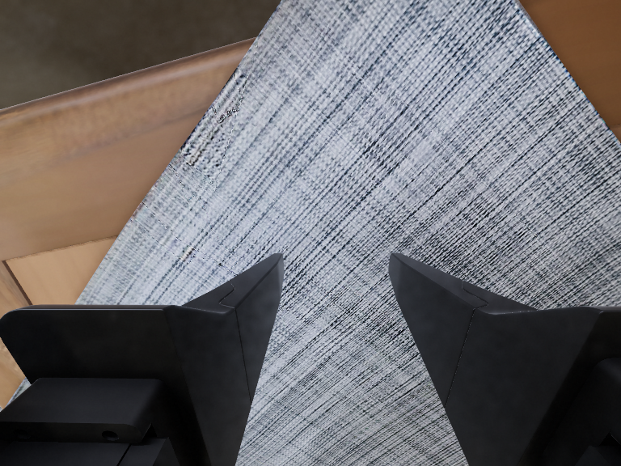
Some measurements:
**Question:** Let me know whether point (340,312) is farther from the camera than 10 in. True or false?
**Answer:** false

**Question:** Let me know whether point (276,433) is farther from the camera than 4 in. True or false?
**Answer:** true

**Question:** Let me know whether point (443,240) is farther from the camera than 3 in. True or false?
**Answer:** true

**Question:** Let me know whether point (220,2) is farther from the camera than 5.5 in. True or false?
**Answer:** true

